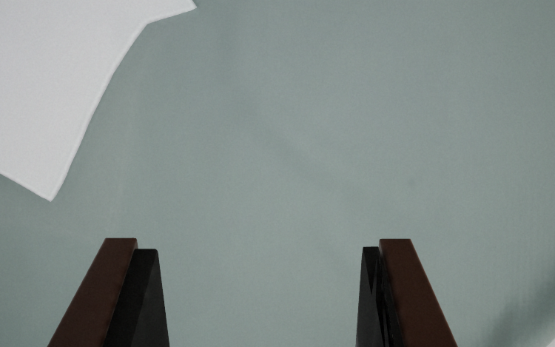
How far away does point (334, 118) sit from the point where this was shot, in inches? It's 9 inches away.
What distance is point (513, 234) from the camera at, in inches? It's 10 inches away.
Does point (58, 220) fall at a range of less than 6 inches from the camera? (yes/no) No.
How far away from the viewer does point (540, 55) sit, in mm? Point (540, 55) sits about 224 millimetres away.
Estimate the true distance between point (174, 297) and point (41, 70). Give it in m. About 0.11 metres, straight-line.
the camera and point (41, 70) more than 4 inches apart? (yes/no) Yes.
